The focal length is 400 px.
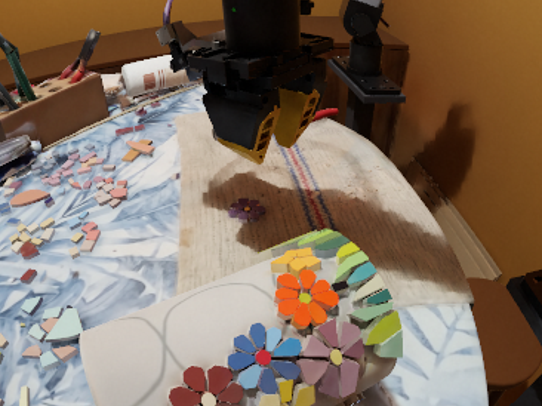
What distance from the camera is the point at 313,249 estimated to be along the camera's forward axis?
0.230 metres

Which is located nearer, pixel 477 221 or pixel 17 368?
pixel 17 368

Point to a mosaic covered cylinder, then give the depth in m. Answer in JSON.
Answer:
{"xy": [228, 403], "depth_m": 0.164}

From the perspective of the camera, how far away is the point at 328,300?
191 millimetres

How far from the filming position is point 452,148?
1217 millimetres

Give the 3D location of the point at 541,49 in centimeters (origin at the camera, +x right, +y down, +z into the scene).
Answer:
(64.0, -37.7, 75.4)

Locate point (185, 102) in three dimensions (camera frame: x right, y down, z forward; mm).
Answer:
(-143, -172, 657)

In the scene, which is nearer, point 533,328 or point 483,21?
point 533,328

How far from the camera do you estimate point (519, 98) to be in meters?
0.868

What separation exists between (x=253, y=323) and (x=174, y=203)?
272mm

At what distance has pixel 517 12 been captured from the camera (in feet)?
2.628

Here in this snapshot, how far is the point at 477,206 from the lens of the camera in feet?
3.636

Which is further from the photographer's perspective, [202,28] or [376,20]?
[202,28]

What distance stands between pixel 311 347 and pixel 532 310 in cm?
24.7

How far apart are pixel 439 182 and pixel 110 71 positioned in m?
1.187

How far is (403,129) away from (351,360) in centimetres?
149.5

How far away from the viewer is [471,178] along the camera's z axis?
112.7 cm

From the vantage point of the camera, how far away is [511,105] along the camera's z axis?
2.959 feet
